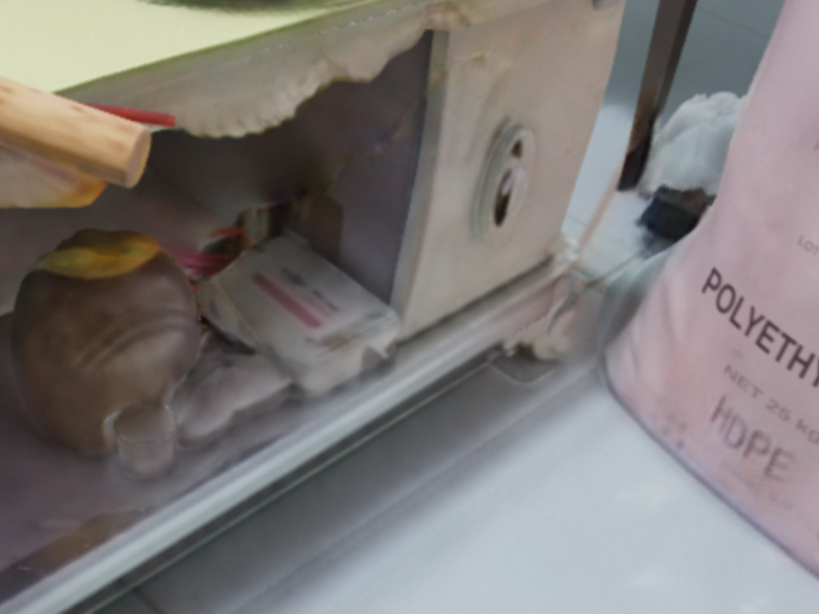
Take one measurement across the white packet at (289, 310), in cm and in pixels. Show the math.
True size ~ 15.4 cm
Opposite edges: (229, 263), (364, 369)
Size in the image = sqrt((364 - 229)**2 + (369 - 263)**2) = 172 px
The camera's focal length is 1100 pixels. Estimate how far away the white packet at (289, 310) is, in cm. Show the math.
Depth = focal length * true size / size in the image = 1100 * 15.4 / 172 = 98.5 cm
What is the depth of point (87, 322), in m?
0.777
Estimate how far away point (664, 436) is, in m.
1.112
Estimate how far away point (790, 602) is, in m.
0.985
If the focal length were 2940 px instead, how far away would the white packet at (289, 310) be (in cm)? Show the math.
Depth = focal length * true size / size in the image = 2940 * 15.4 / 172 = 263.2 cm
